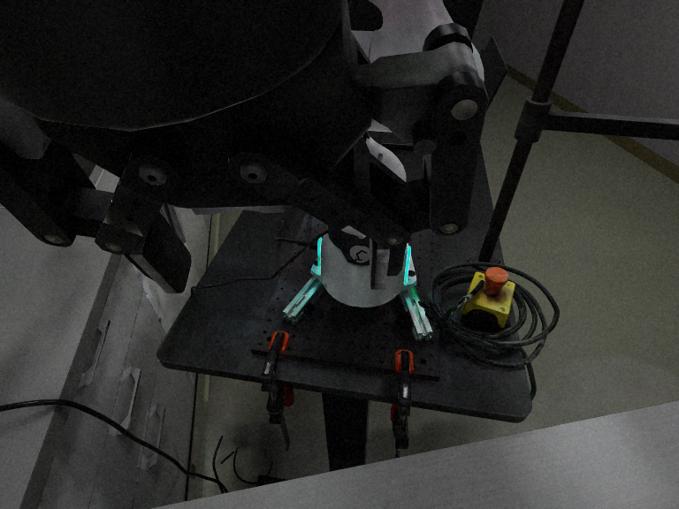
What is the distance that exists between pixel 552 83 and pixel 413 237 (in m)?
0.384

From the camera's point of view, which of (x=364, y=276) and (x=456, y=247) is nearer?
(x=364, y=276)

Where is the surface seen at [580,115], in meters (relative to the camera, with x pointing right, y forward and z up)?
(0.355, 0.574, 0.205)

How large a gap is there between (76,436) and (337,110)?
83.6 cm

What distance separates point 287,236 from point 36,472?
0.566 m

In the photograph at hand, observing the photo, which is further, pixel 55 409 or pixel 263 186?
pixel 55 409

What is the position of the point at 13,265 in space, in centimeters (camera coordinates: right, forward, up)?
(-69.9, 83.5, -2.4)

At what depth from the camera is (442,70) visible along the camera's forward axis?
0.089 metres

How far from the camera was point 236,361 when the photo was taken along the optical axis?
2.080 feet

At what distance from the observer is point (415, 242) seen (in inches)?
32.64

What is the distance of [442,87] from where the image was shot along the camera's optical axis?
0.086 metres

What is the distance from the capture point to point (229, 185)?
4.41 inches

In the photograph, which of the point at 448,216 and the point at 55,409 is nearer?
the point at 448,216

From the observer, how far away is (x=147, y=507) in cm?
93.8

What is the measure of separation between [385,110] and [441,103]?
0.014 m

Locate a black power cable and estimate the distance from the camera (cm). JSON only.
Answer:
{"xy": [135, 440], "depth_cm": 78.6}

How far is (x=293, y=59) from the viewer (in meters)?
0.065

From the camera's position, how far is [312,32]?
6.6 cm
